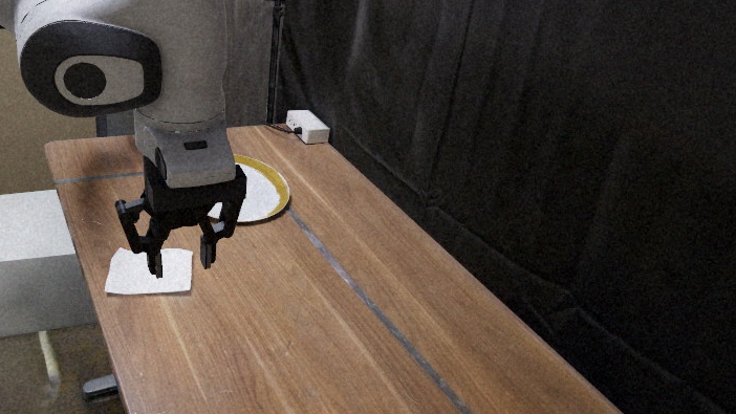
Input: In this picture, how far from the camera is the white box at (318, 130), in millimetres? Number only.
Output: 1767
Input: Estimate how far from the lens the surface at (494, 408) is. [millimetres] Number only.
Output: 1027
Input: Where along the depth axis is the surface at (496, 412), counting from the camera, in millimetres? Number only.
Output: 1020
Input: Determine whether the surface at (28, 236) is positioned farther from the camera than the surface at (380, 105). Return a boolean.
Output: true
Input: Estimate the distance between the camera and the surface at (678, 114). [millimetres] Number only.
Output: 961
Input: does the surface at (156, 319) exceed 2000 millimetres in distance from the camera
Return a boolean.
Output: false
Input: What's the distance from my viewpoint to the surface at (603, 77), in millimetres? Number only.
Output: 1056
